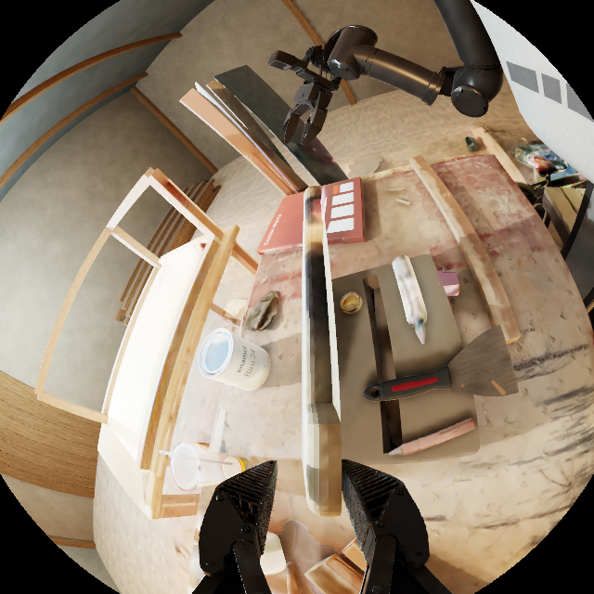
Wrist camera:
how far left or right do the fingers have to go to be in line with the grey metal scraper at 493,360
=> Right 25.3 centimeters
Gripper-frame vertical error to pixel 342,376?
=> Up 0.4 centimeters
wrist cam: the grey metal scraper at 493,360 above or below the jaws' center line, how far
=> Up 3.6 centimeters
Gripper-to-glue bottle at 416,311 alignment offset, please.
=> Right 16.2 centimeters, then up 10.4 centimeters
Straight-line distance, gripper fingertips to the clear plastic cup at 198,469?
=> 30.8 centimeters
Align with pixel 432,506: left or right?
=> Right
What distance lies between pixel 273,411 and the tips of the gripper?
=> 35.0 centimeters
Give the lateral move that would center the gripper on pixel 342,376.
=> Right 6.3 centimeters
